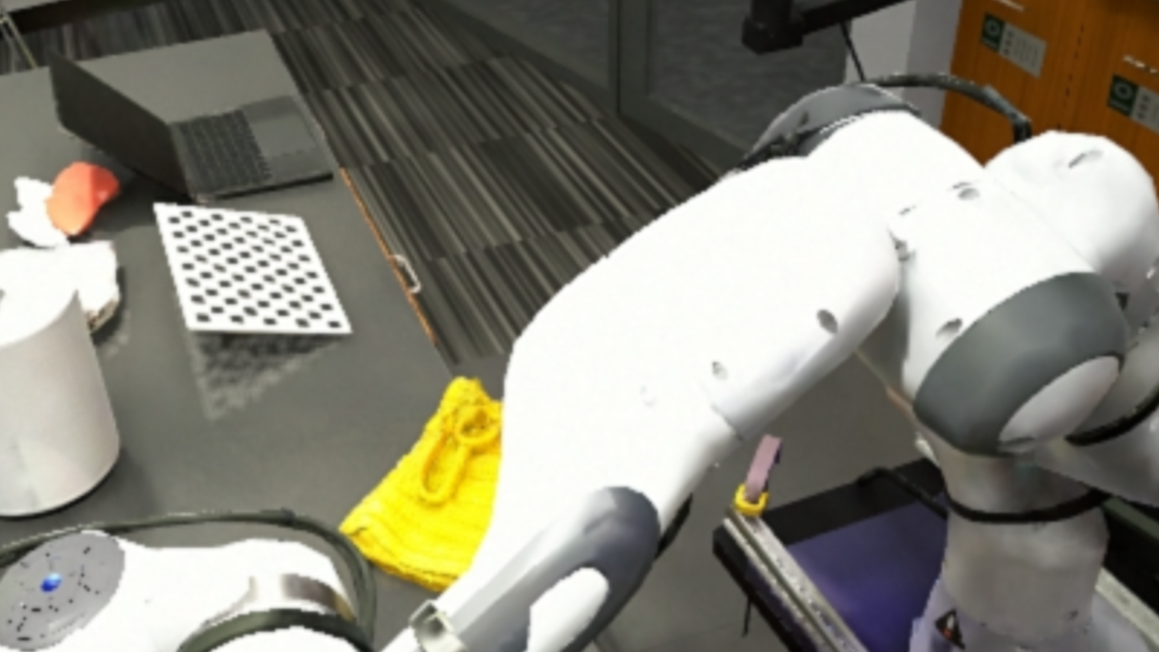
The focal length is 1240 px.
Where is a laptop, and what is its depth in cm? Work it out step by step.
Position in the image: (291, 146)
Edges: (55, 111), (327, 163)
Size in pixels = √((327 - 55)² + (163 - 111)²) = 277 px
Actual size ≈ 38.9 cm
Distance = focal length · actual size / size in pixels = 1240 · 38.9 / 277 = 174.1 cm
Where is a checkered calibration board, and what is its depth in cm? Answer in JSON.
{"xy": [239, 265], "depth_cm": 155.7}
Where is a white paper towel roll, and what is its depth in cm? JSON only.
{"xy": [59, 433], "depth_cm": 121.4}
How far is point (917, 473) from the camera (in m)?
1.357
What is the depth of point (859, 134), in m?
0.628
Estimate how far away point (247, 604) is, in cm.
59.9
